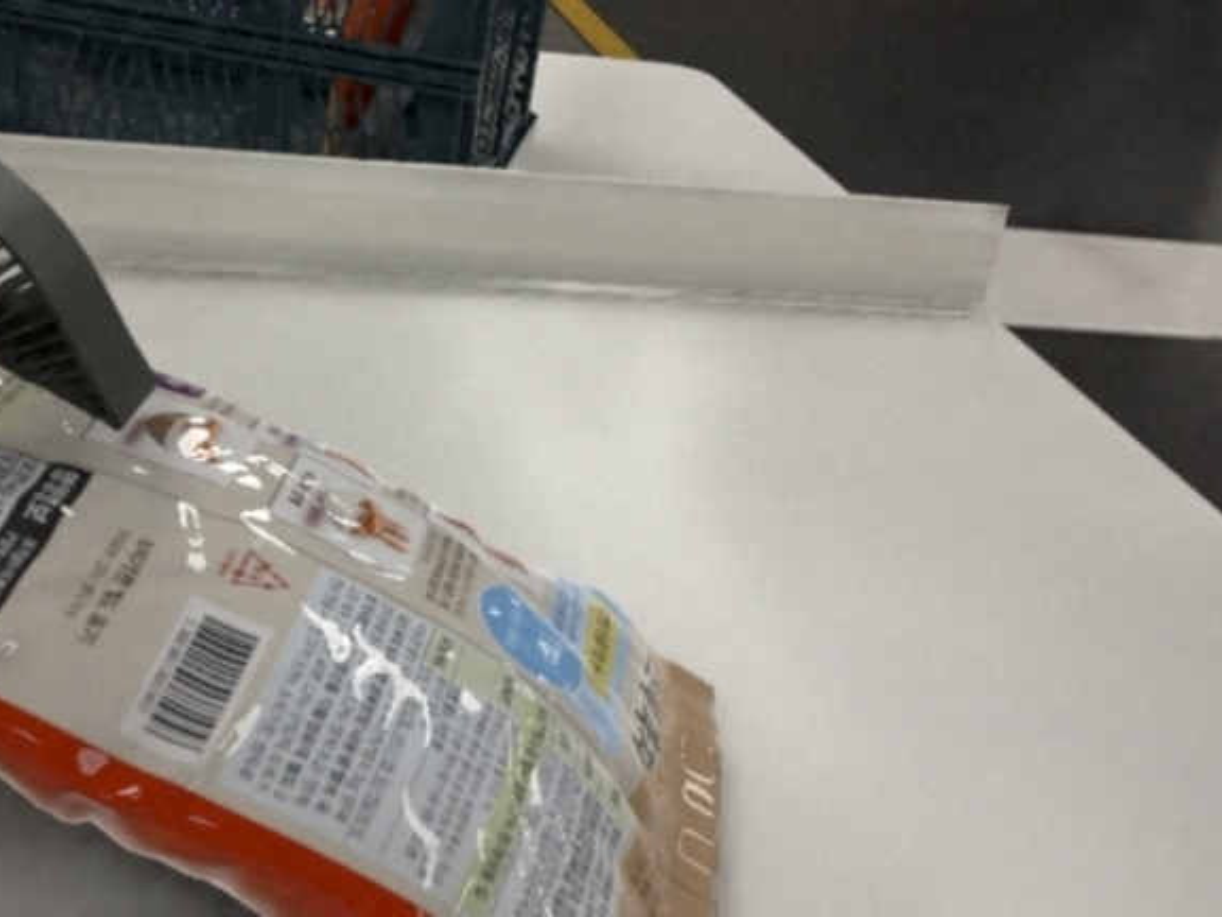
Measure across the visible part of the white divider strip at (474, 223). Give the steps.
Real size ~ 4.7 cm
Opposite edges: (470, 286), (478, 168)
Size in pixels = sqrt((478 - 470)**2 + (286 - 168)**2) = 118 px
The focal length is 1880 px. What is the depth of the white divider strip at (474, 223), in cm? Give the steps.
Depth = focal length * real size / size in pixels = 1880 * 4.7 / 118 = 74.9 cm
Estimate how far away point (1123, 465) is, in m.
0.663
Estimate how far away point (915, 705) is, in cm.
49.2
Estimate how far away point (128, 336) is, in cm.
38.0
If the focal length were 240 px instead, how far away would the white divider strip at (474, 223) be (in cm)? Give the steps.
Depth = focal length * real size / size in pixels = 240 * 4.7 / 118 = 9.6 cm
